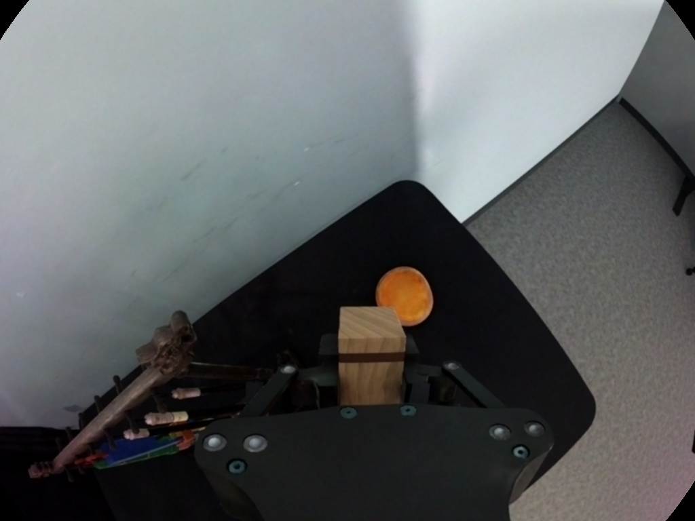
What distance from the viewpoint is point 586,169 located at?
128.3 centimetres

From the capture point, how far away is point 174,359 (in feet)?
0.479

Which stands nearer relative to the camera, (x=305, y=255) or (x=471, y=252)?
(x=471, y=252)

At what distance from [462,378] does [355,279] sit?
1.409 ft

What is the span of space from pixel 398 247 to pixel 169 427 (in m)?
0.457

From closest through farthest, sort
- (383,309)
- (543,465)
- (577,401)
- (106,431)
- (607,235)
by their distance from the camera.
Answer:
(383,309)
(106,431)
(543,465)
(577,401)
(607,235)

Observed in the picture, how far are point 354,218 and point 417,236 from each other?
128 mm

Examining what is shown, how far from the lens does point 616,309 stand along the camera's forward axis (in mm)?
985

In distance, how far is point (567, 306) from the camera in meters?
1.059

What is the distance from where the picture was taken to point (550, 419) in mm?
356

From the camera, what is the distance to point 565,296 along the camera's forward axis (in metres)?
1.078

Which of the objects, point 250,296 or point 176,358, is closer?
point 176,358

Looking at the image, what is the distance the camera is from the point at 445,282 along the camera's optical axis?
1.585 feet

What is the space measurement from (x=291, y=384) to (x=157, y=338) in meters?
0.095

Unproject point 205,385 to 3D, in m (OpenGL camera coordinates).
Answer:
(-0.285, -0.252, -0.484)

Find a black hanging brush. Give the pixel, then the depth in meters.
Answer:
[196, 391], 0.187 meters

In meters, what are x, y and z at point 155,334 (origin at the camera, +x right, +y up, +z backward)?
(-0.108, -0.042, -0.131)

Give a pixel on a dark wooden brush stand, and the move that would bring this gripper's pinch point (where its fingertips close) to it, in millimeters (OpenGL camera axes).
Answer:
[170, 348], offset (-113, -10, -18)

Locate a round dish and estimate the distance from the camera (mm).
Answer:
[393,284], 490 mm

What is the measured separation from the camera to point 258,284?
1.783 ft
